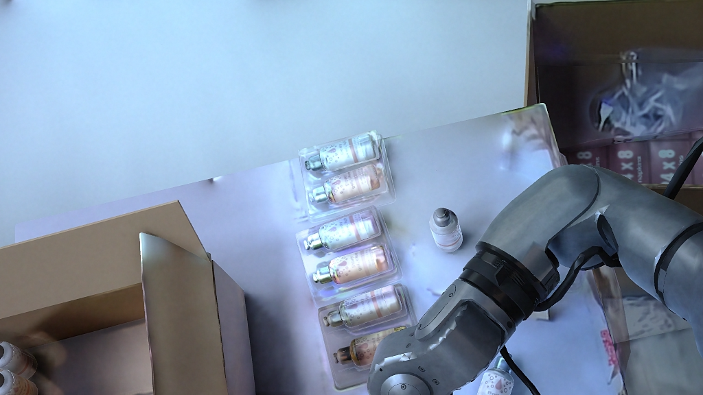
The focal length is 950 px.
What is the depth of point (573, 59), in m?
1.562
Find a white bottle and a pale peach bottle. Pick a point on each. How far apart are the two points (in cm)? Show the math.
White bottle: at (338, 151), depth ≈ 101.3 cm
Pale peach bottle: at (351, 265), depth ≈ 95.8 cm
Offset across the image ≈ 11.8 cm
Depth offset = 101.3 - 95.8 = 5.5 cm
Straight-line distance = √(offset across the image² + depth offset²) = √(11.8² + 5.5²) = 13.0 cm
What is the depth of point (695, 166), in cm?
144.6
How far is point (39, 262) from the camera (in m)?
0.897
